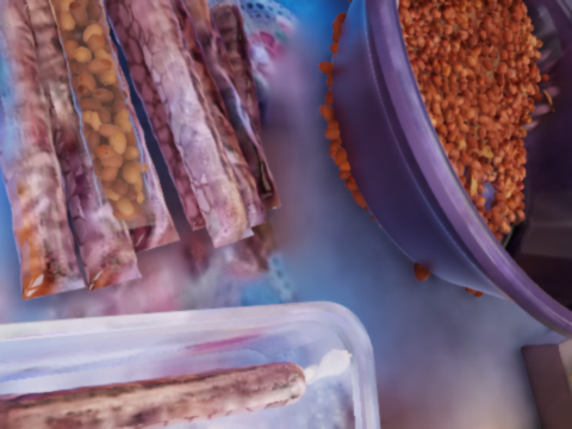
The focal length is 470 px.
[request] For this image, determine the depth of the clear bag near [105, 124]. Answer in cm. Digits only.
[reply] 19.7
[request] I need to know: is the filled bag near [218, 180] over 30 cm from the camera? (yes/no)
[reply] No
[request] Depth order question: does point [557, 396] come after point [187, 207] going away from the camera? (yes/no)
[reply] Yes
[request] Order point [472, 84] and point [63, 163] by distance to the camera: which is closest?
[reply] point [63, 163]
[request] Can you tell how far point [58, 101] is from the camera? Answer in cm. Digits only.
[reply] 20.5
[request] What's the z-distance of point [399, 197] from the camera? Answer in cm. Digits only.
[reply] 27.3
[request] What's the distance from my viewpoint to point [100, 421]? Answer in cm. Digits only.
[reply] 18.0
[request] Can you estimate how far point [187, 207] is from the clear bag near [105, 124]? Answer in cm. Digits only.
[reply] 5.7
